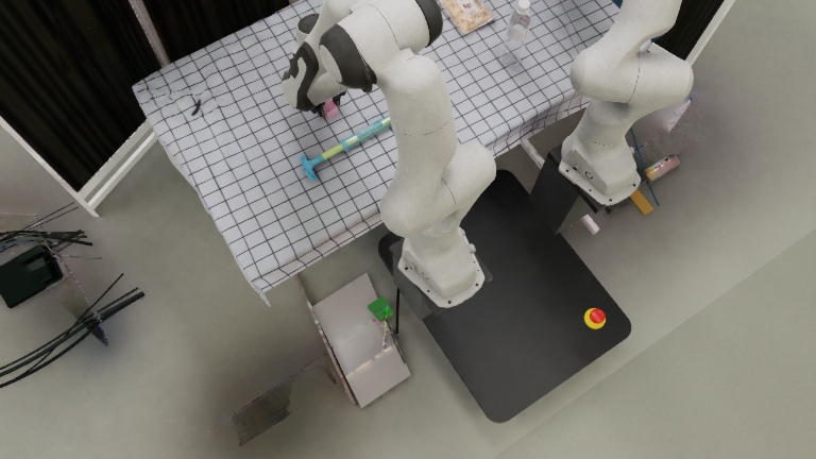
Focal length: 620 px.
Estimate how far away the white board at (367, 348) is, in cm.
213.7
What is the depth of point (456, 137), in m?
1.118
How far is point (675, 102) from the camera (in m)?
1.334
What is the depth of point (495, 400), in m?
1.912
